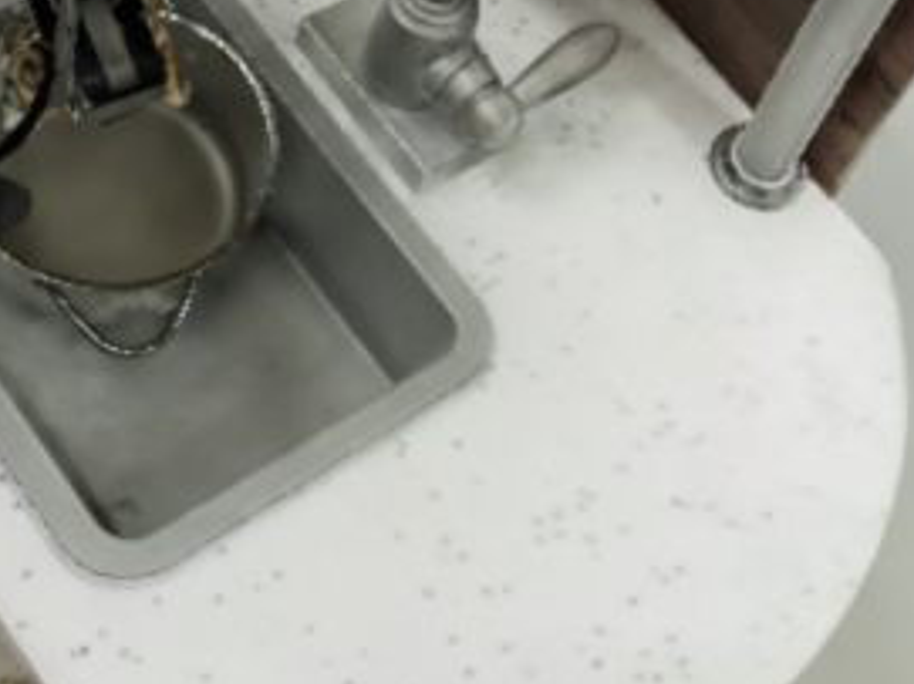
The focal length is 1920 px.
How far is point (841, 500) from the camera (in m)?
0.78
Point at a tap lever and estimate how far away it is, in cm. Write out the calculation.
Location: (470, 92)
Opposite edges: (460, 124), (588, 23)
Size in the image = sqrt((588 - 460)^2 + (124 - 23)^2) = 163 px
Real size: about 6.9 cm
Distance = focal length * real size / size in the image = 1920 * 6.9 / 163 = 81.3 cm
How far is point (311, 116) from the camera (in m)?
0.80
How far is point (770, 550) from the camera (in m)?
0.76
